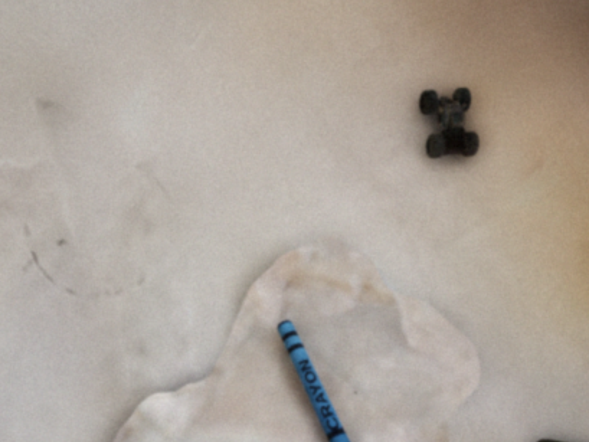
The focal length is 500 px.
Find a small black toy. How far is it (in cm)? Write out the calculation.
Position in the image: (458, 101)
Edges: (444, 96), (454, 153)
Size in the image = sqrt((454 - 444)^2 + (153 - 96)^2) = 58 px
Physical size: about 3.3 cm
Distance from the camera = focal length * physical size / size in the image = 500 * 3.3 / 58 = 28.4 cm
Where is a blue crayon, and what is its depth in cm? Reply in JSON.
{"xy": [323, 415], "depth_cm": 21.0}
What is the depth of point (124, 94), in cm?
27.8
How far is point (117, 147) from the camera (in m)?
0.272
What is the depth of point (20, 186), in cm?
26.7
